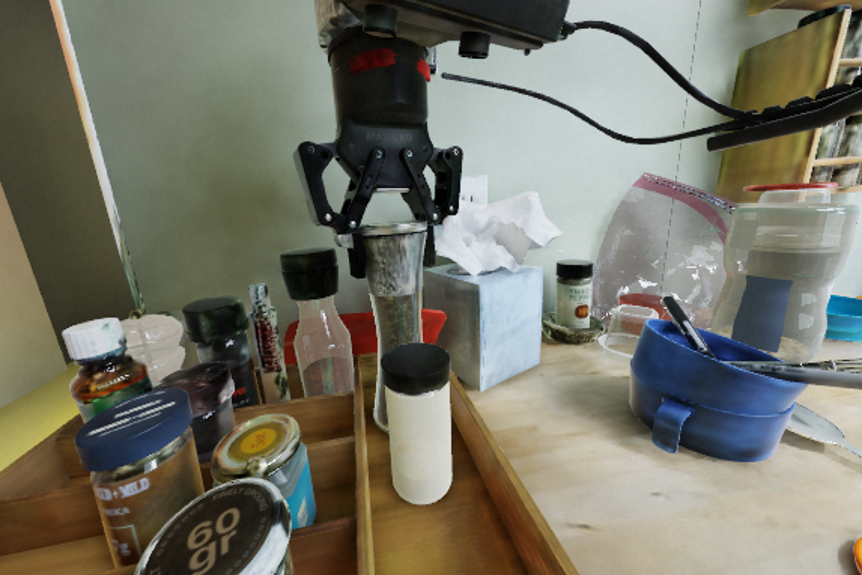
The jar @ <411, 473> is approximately 4 centimeters in width.
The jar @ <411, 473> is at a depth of 21 centimeters.
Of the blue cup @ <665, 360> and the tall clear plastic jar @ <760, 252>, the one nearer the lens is the blue cup.
